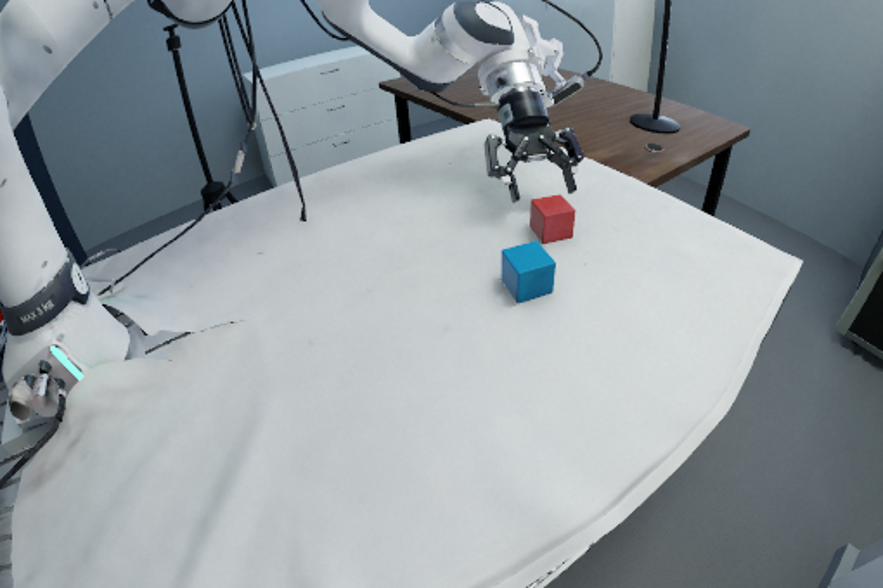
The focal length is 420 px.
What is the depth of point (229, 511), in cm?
26.2
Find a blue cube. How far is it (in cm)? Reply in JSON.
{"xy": [528, 282], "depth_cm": 48.7}
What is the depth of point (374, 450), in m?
0.341
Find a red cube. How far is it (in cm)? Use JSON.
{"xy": [549, 229], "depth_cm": 58.8}
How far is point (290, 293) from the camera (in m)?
0.520
